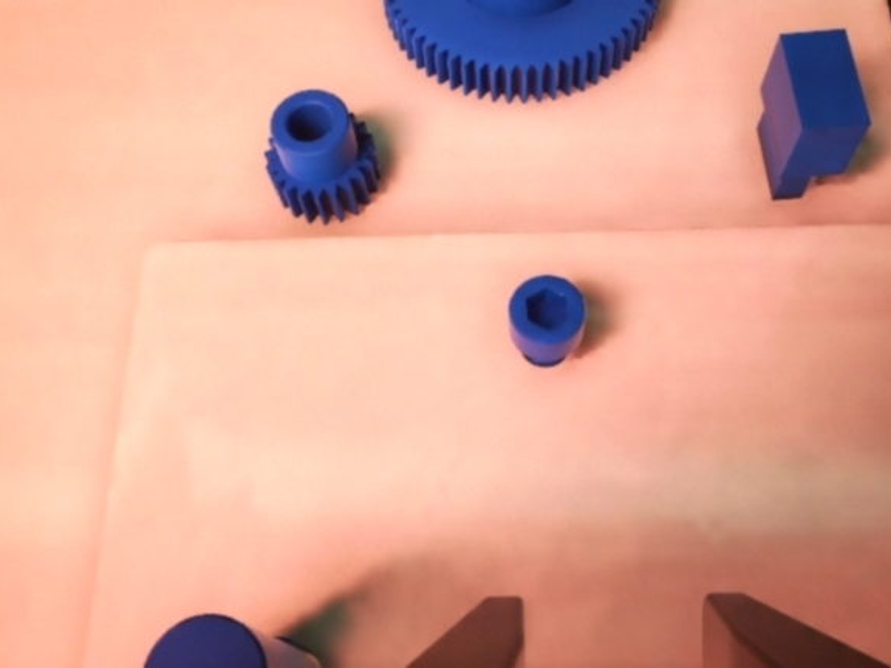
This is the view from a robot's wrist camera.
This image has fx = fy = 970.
What's the range from the camera to the small blue fastener @ (545, 340)? Use a full sentence.
=> From the look of it, the small blue fastener @ (545, 340) is 15.6 cm from the camera.
how far do I still have to push forward to be even with point (187, 39)
Use a full sentence.
=> Moving straight along its axis, the tool tip reaches the level of point (187, 39) after 12.7 cm.
how far left right up down to get on the small blue fastener @ (545, 340)
Use a full sentence.
=> The horizontal and vertical correction to target the small blue fastener @ (545, 340) is 0.6 cm left and 2.3 cm up.
What would it take, sideways and vertically, for the arm to point at point (187, 39)? Use a full sentence.
=> The sideways and vertical offset from the gripper's axis to point (187, 39) is 8.4 cm left and 7.7 cm up.
